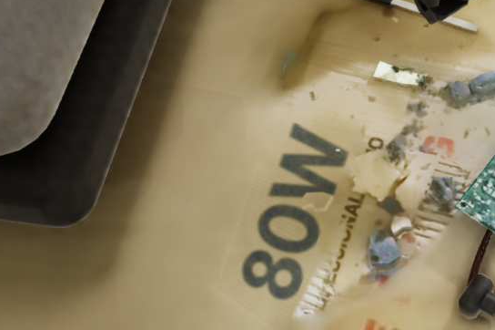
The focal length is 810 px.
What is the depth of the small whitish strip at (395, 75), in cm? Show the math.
Real size ≈ 3.9 cm
Opposite edges: (375, 69), (423, 85)
Size in the image = sqrt((423 - 375)^2 + (85 - 69)^2) = 51 px
Depth = focal length * real size / size in the image = 810 * 3.9 / 51 = 61.9 cm
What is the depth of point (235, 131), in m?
0.615
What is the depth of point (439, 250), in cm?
53.2
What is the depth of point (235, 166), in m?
0.596
